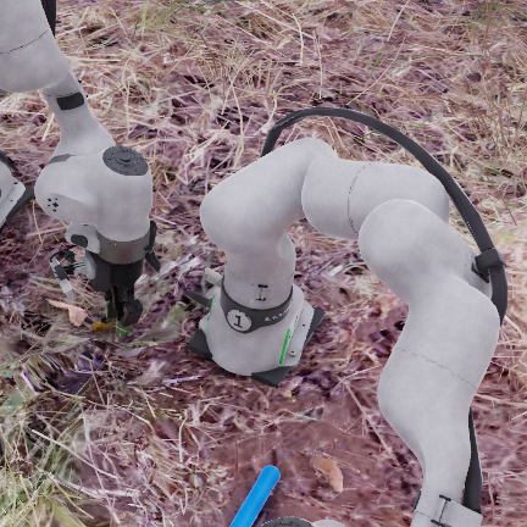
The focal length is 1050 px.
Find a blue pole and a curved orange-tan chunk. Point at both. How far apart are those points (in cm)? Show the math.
Blue pole: at (240, 517), depth ≈ 151.1 cm
Curved orange-tan chunk: at (337, 477), depth ≈ 161.3 cm
Offset across the image ≈ 15.3 cm
Depth offset = 161.3 − 151.1 = 10.2 cm
Total distance = √(offset across the image² + depth offset²) = √(15.3² + 10.2²) = 18.4 cm
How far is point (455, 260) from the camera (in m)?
1.29
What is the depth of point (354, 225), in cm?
141.9
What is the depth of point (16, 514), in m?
1.44
